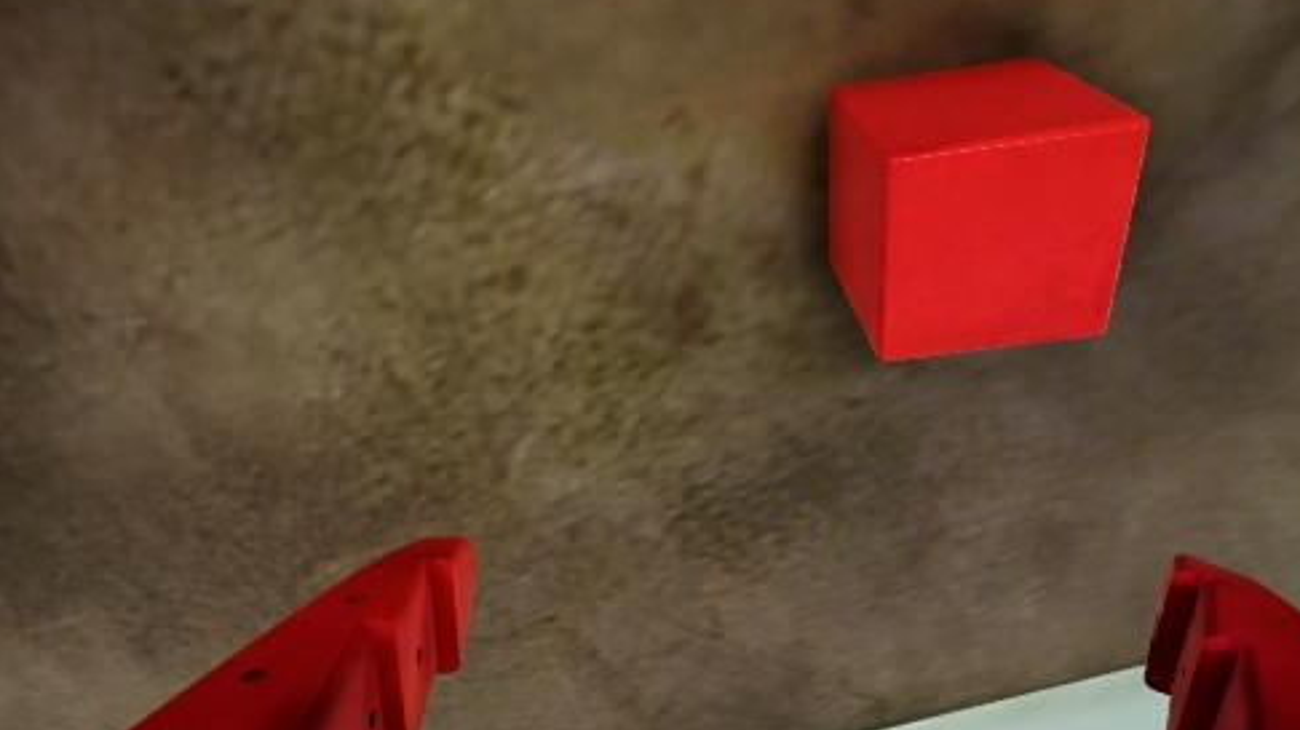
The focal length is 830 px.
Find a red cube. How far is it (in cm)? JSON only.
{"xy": [1031, 161], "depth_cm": 11.9}
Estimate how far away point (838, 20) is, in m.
0.14
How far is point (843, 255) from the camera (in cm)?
15.4
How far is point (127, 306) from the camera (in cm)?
17.0
